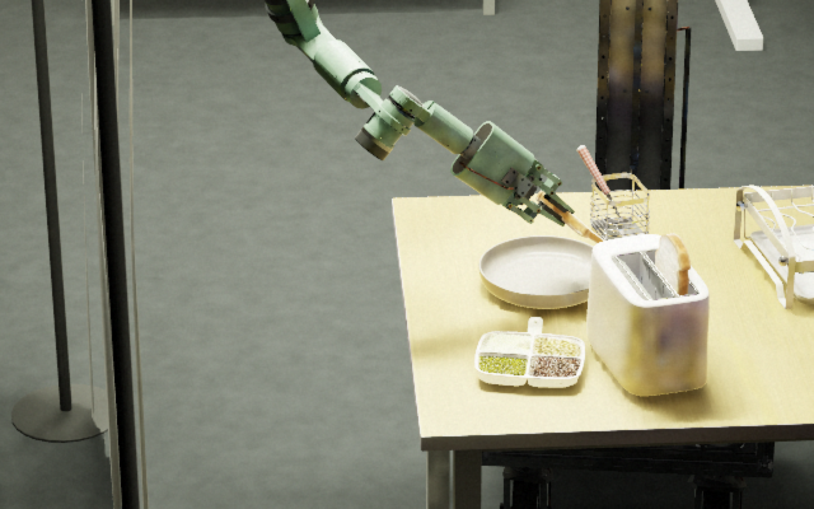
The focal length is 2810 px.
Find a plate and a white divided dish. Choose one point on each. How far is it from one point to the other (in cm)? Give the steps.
Plate: at (522, 271), depth ≈ 454.7 cm
White divided dish: at (532, 326), depth ≈ 435.5 cm
Difference across the image ≈ 8.4 cm
Depth difference = 454.7 - 435.5 = 19.2 cm
Straight-line distance = sqrt(difference across the image^2 + depth difference^2) = sqrt(8.4^2 + 19.2^2) = 21.0 cm
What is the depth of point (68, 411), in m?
5.608
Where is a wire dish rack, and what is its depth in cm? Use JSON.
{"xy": [794, 266], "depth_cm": 440.4}
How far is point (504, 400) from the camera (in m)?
4.192
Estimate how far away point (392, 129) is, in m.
4.228
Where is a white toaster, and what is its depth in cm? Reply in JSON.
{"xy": [665, 348], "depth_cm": 414.3}
